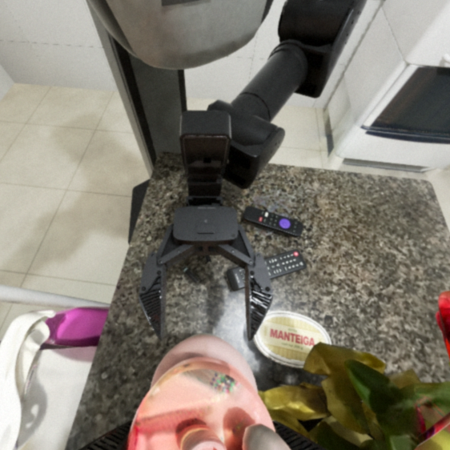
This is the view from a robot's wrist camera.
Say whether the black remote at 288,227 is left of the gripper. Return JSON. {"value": false}
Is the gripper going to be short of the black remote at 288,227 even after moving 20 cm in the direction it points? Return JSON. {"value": true}
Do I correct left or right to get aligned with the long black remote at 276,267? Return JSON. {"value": "right"}
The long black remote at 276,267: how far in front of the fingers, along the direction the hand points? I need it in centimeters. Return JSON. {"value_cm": 27.4}
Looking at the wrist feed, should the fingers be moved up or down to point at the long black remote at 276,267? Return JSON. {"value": "up"}
